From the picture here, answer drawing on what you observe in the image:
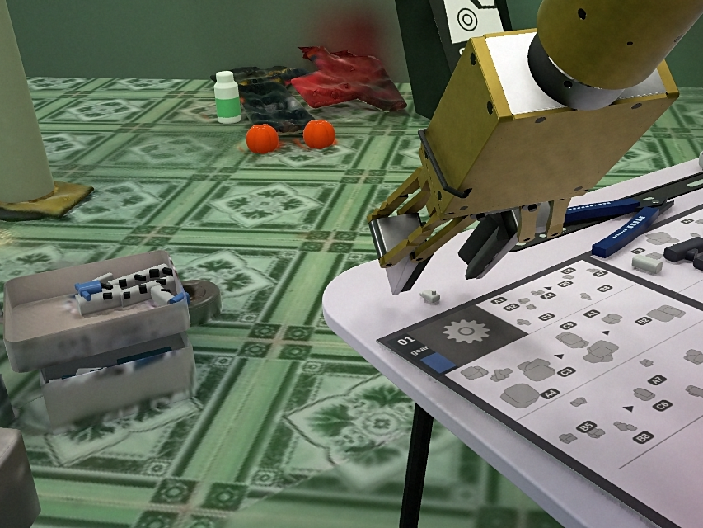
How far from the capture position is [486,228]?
19.95 inches

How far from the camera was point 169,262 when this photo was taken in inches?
41.75

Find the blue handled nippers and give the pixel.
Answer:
(653, 207)

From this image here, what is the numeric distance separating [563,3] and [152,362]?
717mm

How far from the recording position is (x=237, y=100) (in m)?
1.940

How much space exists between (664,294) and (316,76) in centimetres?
165.0

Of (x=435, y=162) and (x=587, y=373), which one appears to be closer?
(x=435, y=162)

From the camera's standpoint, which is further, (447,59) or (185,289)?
(447,59)

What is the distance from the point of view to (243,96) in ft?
6.641

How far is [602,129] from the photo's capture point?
0.349 meters

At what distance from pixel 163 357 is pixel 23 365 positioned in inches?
5.77

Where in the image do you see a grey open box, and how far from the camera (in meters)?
[58, 325], 0.978 meters

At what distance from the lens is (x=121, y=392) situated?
90.9 cm

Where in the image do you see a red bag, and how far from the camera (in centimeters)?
(366,81), 205.1 centimeters

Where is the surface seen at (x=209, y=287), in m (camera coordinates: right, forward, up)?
(-0.195, 1.133, -0.032)

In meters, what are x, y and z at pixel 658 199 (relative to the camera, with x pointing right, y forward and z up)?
(0.255, 0.677, 0.054)

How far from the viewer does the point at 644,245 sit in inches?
24.05

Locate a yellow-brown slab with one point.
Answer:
[59, 202]

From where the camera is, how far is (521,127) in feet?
1.072

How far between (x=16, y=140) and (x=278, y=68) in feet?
3.197

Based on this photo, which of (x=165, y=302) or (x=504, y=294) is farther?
(x=165, y=302)
